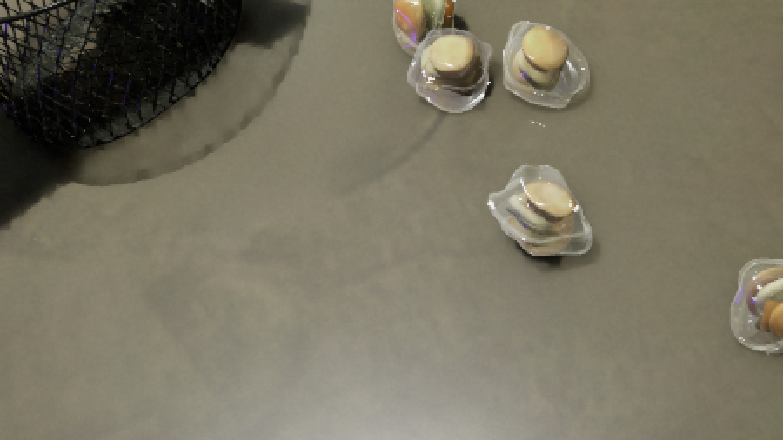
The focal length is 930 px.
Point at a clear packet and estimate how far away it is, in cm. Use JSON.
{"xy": [564, 225], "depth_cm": 41.2}
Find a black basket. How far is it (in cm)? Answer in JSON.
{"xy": [159, 101], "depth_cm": 52.9}
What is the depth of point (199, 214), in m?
0.48
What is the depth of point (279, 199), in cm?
47.8
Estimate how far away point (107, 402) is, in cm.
41.8
